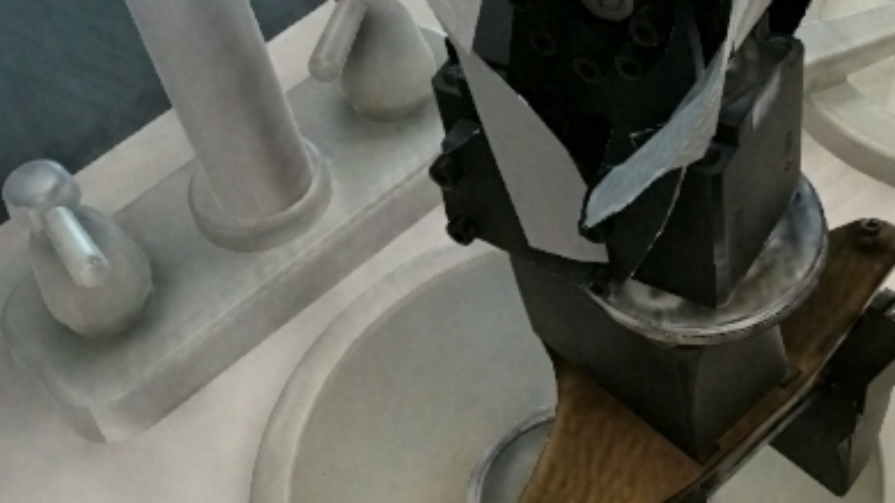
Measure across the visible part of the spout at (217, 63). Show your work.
Real size ≈ 1.8 cm
Edge pixels: (163, 87), (263, 43)
Size in the image = √((263 - 163)² + (87 - 43)²) = 109 px
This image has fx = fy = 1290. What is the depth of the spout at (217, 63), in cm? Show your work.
Depth = focal length × real size / size in the image = 1290 × 1.8 / 109 = 21.3 cm
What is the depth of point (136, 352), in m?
0.333
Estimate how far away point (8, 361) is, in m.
0.355
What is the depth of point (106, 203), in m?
0.385
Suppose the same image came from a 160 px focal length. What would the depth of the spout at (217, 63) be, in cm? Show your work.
Depth = focal length × real size / size in the image = 160 × 1.8 / 109 = 2.6 cm
